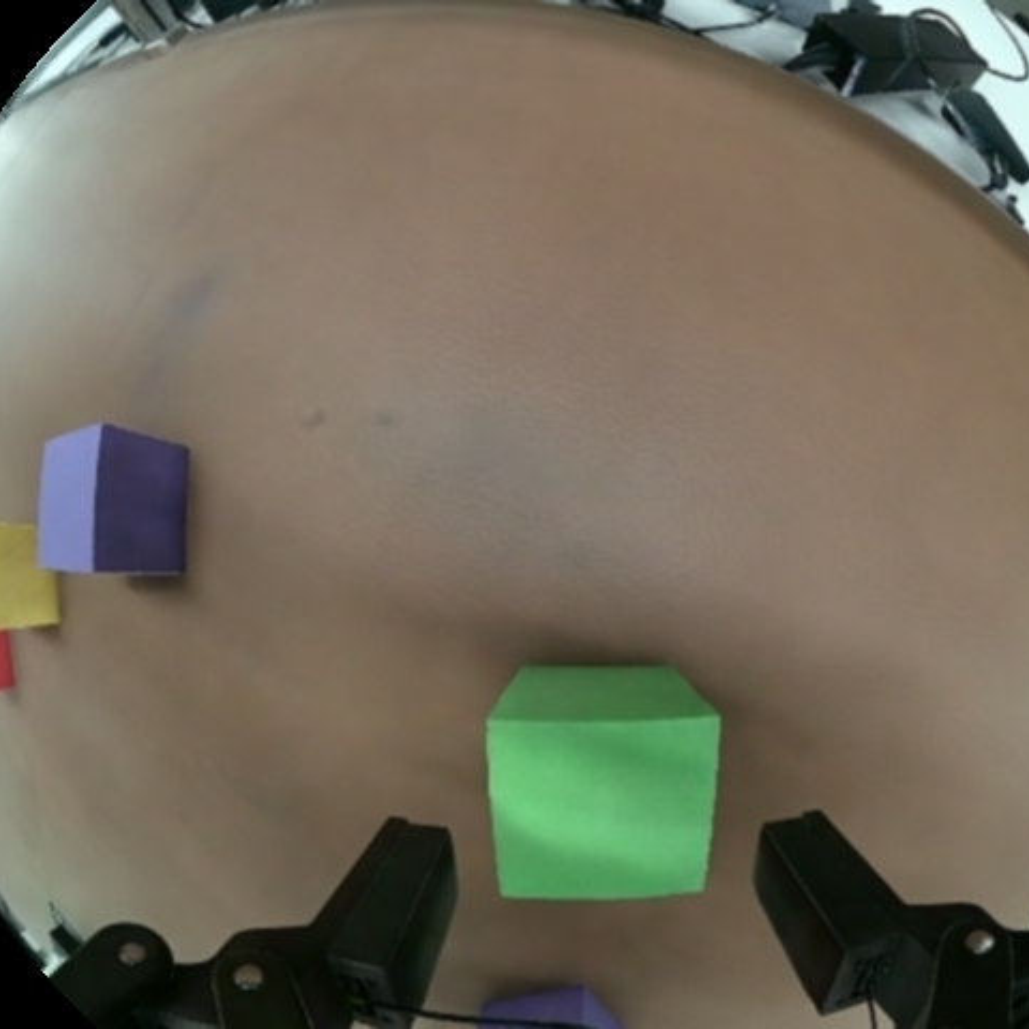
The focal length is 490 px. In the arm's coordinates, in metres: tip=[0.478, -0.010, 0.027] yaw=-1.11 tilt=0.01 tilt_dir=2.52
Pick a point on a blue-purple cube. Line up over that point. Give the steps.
Blue-purple cube: pixel (125, 494)
Going straight down, the gripper lands at: (603, 817)
Error right in the picture ~ -0.194 m
Error up in the picture ~ 0.092 m
Picture right, in the arm's axes = (cos(yaw), sin(yaw)) = (cos(-1.11), sin(-1.11)) = (0.445, -0.896)
Picture up, in the arm's axes = (-sin(yaw), cos(yaw)) = (0.896, 0.445)
Move = error right * picture right + error up * picture up = -0.194 * (0.445, -0.896) + 0.092 * (0.896, 0.445) = (-0.004, 0.215) m
New position = tip + move = (0.478, -0.010) + (-0.004, 0.215) = (0.474, 0.205) m
Length of the move = sqrt((-0.004)**2 + 0.215**2) = 0.215 m
Lined up already (within 0.02 m)? 0.215 >= 0.02, so no
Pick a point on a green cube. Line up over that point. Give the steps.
Green cube: pixel (569, 804)
Going straight down, the gripper lands at: (603, 817)
Error right in the picture ~ -0.009 m
Error up in the picture ~ 0.004 m
Picture right, in the arm's axes = (cos(yaw), sin(yaw)) = (cos(-1.11), sin(-1.11)) = (0.445, -0.896)
Picture up, in the arm's axes = (-sin(yaw), cos(yaw)) = (0.896, 0.445)
Move = error right * picture right + error up * picture up = -0.009 * (0.445, -0.896) + 0.004 * (0.896, 0.445) = (0.000, 0.010) m
New position = tip + move = (0.478, -0.010) + (0.000, 0.010) = (0.478, 0.000) m
Length of the move = sqrt(0.000**2 + 0.010**2) = 0.010 m
Lined up already (within 0.02 m)? 0.010 < 0.02, so yes
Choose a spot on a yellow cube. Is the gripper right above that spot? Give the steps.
Yellow cube: pixel (41, 594)
Going straight down, the gripper lands at: (603, 817)
Error right in the picture ~ -0.337 m
Error up in the picture ~ 0.036 m
Picture right, in the arm's axes = (cos(yaw), sin(yaw)) = (cos(-1.11), sin(-1.11)) = (0.445, -0.896)
Picture up, in the arm's axes = (-sin(yaw), cos(yaw)) = (0.896, 0.445)
Move = error right * picture right + error up * picture up = -0.337 * (0.445, -0.896) + 0.036 * (0.896, 0.445) = (-0.118, 0.318) m
New position = tip + move = (0.478, -0.010) + (-0.118, 0.318) = (0.360, 0.308) m
Length of the move = sqrt((-0.118)**2 + 0.318**2) = 0.339 m
Lined up (within 0.02 m)? 0.339 >= 0.02, so no
